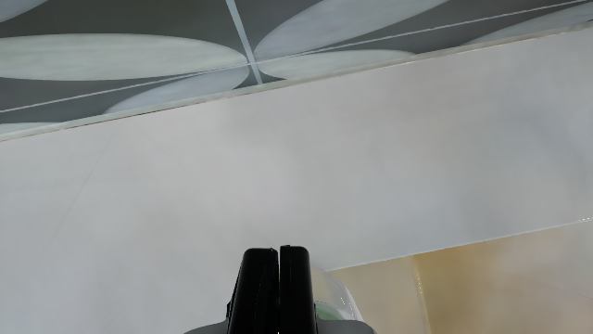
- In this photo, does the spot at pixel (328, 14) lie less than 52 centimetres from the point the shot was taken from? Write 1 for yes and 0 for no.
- 1
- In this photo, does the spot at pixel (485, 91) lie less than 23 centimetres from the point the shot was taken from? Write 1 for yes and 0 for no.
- 0
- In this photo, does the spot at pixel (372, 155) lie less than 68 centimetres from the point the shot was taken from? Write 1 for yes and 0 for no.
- 1
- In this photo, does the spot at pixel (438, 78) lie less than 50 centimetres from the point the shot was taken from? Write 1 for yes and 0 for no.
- 1
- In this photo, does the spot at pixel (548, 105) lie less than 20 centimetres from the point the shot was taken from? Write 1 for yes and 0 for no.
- 0
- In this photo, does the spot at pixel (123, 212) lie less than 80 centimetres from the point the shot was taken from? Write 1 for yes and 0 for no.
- 1
